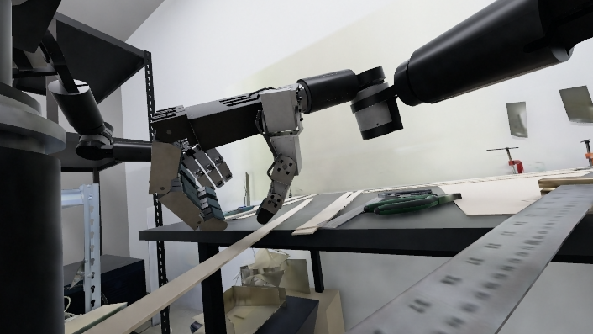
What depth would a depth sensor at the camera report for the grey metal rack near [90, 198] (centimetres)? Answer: Around 61.1cm.
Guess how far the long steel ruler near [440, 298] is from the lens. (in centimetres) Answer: 8.1cm.
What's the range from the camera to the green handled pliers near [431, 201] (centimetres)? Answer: 29.1cm.
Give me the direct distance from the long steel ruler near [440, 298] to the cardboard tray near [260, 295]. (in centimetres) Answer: Around 87.6cm.
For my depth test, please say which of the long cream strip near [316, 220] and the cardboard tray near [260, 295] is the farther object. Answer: The cardboard tray is farther.
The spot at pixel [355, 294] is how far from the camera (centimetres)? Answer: The depth is 98.0cm.
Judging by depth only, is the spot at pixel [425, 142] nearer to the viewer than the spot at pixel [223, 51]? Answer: yep
